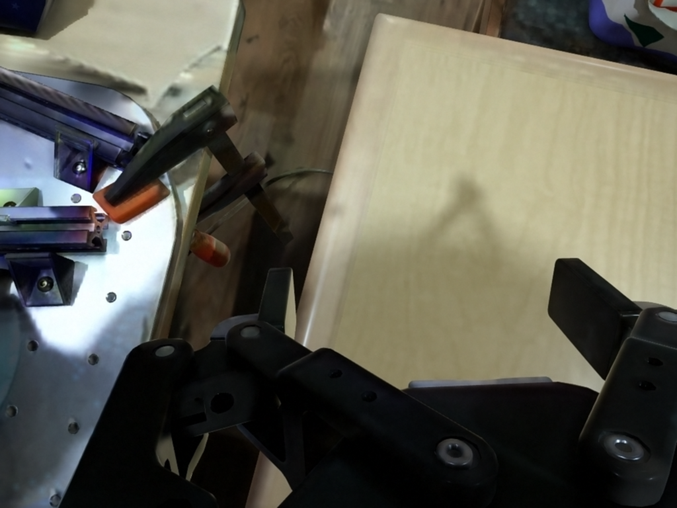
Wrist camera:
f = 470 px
The scene depth at the point at <430, 159> is 32.1 centimetres.
The scene depth at the point at <572, 481> is 7.3 centimetres.
The scene depth at the point at <652, 276> is 30.3 centimetres.
The scene depth at the point at <650, 364> is 9.1 centimetres.
The scene depth at the point at <230, 501> is 66.1 centimetres.
The scene depth at the point at <454, 491> is 6.5 centimetres.
The range from the camera to the point at <122, 316> is 30.4 centimetres.
